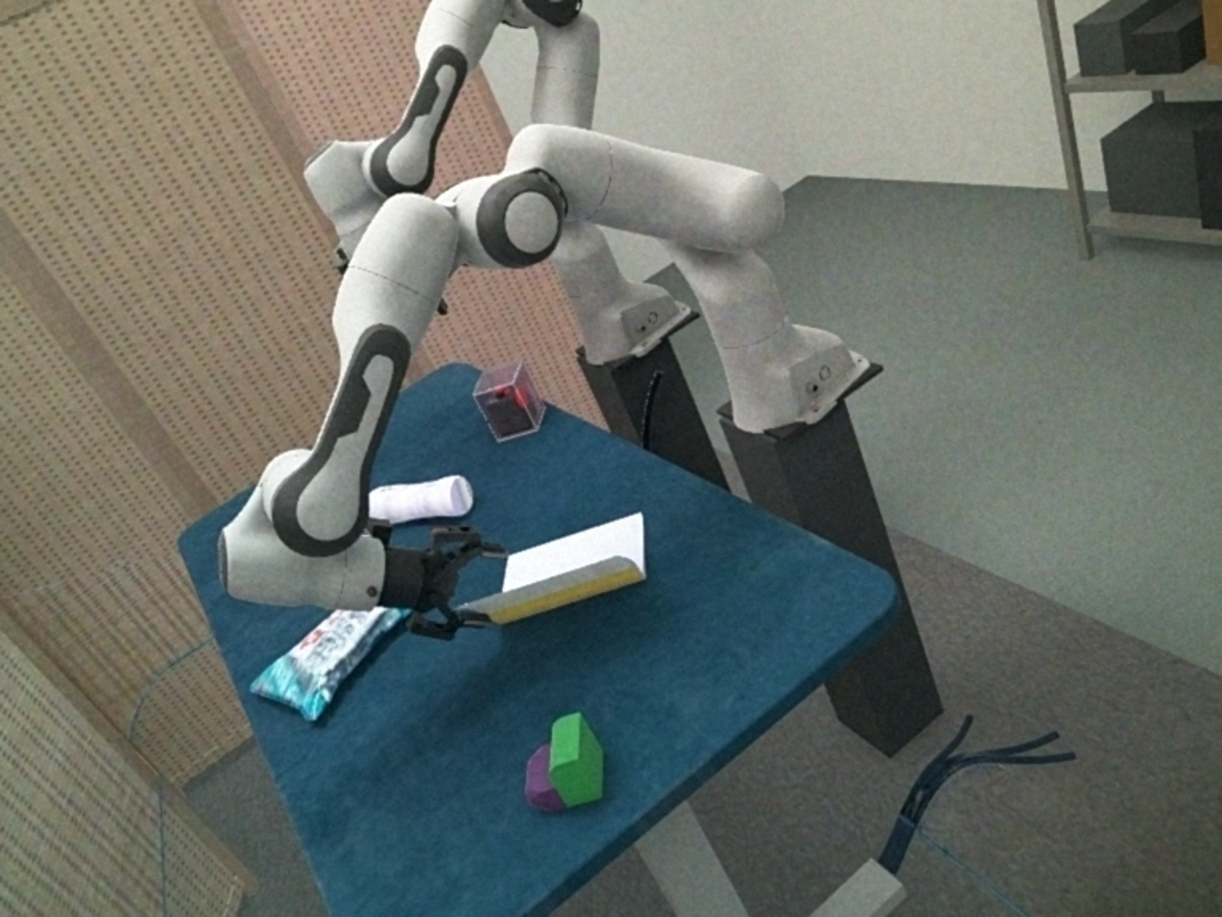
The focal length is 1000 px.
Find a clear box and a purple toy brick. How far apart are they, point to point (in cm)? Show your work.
Clear box: at (502, 392), depth: about 175.3 cm
Purple toy brick: at (540, 793), depth: about 103.4 cm
Difference in the image plane: about 47.8 cm
Depth difference = 175.3 - 103.4 = 71.9 cm
Distance = sqrt(difference in the image plane^2 + depth difference^2) = sqrt(47.8^2 + 71.9^2) = 86.3 cm
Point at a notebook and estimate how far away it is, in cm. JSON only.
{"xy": [541, 581], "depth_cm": 120.8}
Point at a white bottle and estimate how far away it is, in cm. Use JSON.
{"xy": [455, 492], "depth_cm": 162.3}
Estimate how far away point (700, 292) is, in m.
1.415
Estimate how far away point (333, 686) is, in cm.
135.1
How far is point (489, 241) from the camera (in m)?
1.128
